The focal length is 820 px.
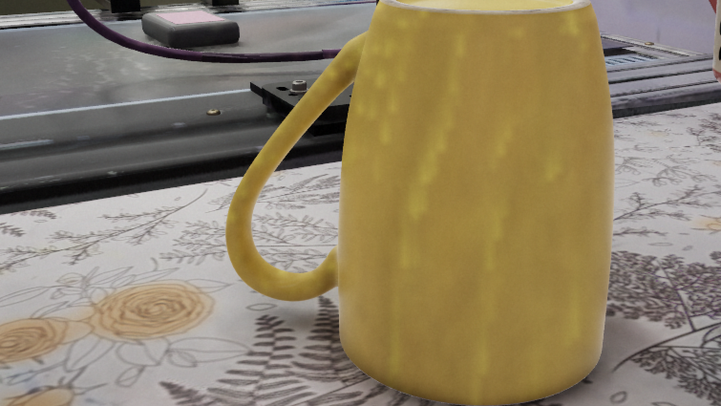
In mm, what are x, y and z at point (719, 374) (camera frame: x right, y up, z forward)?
(103, -49, 234)

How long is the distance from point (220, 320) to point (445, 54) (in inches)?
4.71

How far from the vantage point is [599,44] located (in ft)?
0.693

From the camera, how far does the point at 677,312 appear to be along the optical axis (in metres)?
0.268

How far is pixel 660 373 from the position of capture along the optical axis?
0.769 feet

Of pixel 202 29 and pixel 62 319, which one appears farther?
pixel 202 29

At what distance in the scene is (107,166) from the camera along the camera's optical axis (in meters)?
0.414

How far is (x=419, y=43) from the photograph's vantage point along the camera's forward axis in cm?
20.0

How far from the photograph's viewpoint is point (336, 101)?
18.22 inches

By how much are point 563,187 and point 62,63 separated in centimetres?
53.1

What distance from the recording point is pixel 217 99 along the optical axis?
527 millimetres

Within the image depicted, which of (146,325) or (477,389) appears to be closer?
(477,389)

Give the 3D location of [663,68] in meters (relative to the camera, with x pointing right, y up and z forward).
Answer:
(0.233, 0.104, 0.629)

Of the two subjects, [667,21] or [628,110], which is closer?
[628,110]

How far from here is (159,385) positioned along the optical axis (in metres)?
0.230

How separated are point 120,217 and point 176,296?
82mm
